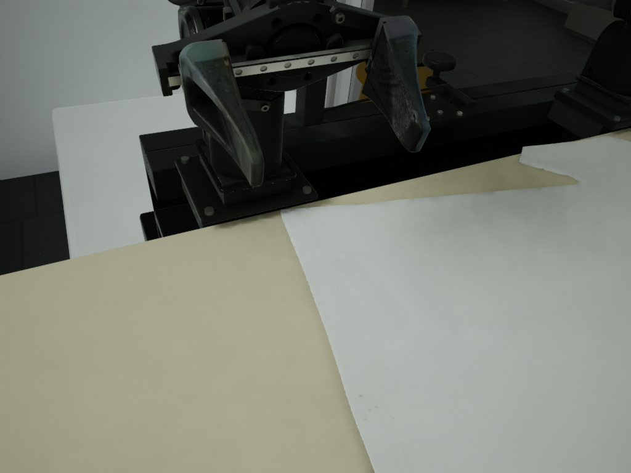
Point (420, 185) — depth? I need it in centimeters. A rough figure will do. Just the number.
Answer:
54
Note to self: check how much farther point (577, 176) is from the camera than point (464, 287). I need it in centimeters. A rough figure will do. Just the number.
Answer:
16
I'd like the distance from the camera to point (483, 458). I need it in centimeters. A rough figure will do. Just the number.
Answer:
30
Depth of point (551, 400) minus depth of point (398, 125)? I need it in centimeters. A rough figure will do. Just the number.
Answer:
7
Less than 21 centimetres from the camera: is that where point (104, 274) is? (yes/no)
Answer:
no
If you measured straight from point (464, 287) to point (420, 185) with a ruler, what would you get? I need it in centimeters. A rough figure will do. Just the number.
Answer:
16
